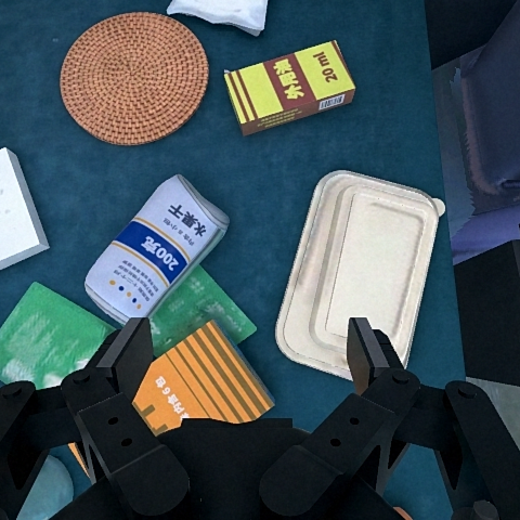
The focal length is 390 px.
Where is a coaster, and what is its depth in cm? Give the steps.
Location: (117, 62)
Opposite edges: (83, 128), (185, 27)
Apparent span = sqrt((185 - 83)**2 + (128 - 27)**2) = 144 px
Real span ~ 15.6 cm
Distance from the camera = focal length * real span / apparent span = 390 * 15.6 / 144 = 42.2 cm
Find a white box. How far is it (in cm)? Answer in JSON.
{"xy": [3, 224], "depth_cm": 36.4}
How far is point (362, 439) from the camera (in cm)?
9.3
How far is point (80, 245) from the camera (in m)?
0.377
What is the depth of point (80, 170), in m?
0.394
